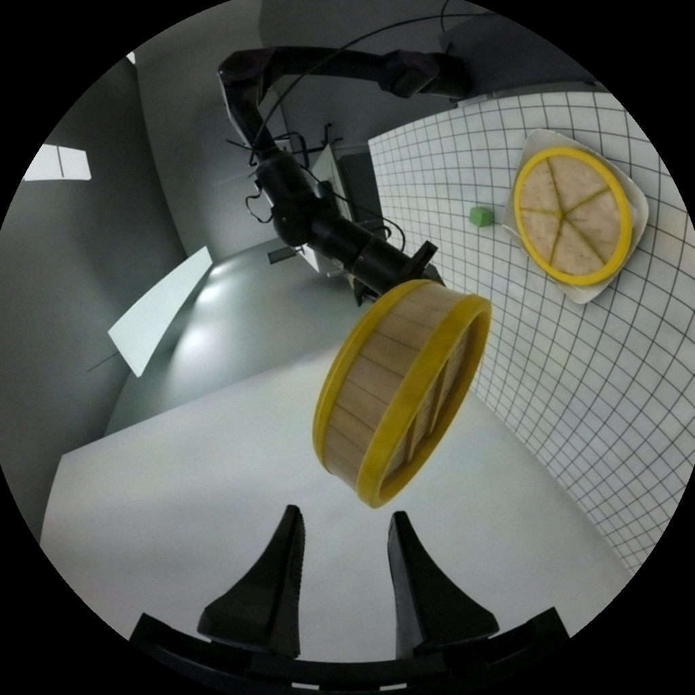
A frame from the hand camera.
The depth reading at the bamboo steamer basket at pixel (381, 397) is 14.6cm.
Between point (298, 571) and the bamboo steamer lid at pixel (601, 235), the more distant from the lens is the bamboo steamer lid at pixel (601, 235).
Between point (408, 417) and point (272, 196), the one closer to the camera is point (408, 417).
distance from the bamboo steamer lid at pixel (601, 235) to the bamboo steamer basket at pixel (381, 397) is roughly 37.9cm
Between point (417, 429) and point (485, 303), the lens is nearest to point (485, 303).
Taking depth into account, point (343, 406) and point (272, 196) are 26.0cm apart.
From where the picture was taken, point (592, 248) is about 21.5cm away.
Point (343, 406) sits 16.1cm from the camera.
